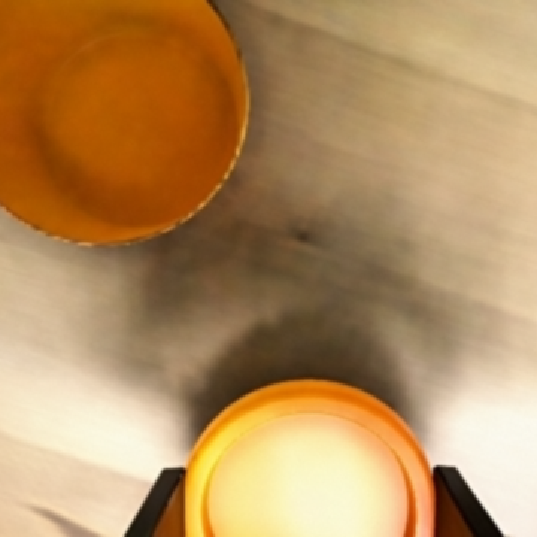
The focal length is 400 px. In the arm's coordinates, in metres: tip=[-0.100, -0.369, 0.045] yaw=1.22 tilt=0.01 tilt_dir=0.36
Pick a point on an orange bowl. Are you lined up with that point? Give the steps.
Orange bowl: at (137, 76)
Spot straight below the gripper: (306, 456)
Error right in the image: about -0.055 m
Error up in the image: about 0.130 m
Image right, in the arm's axes = (cos(yaw), sin(yaw)) = (cos(1.22), sin(1.22)) = (0.344, 0.939)
Image up, in the arm's axes = (-sin(yaw), cos(yaw)) = (-0.939, 0.344)
Move = error right * image right + error up * image up = -0.055 * (0.344, 0.939) + 0.130 * (-0.939, 0.344) = (-0.141, -0.007) m
New position = tip + move = (-0.100, -0.369) + (-0.141, -0.007) = (-0.241, -0.376) m
Length of the move = sqrt((-0.141)^2 + (-0.007)^2) = 0.141 m
Lined up (within 0.02 m)? 0.141 >= 0.02, so no
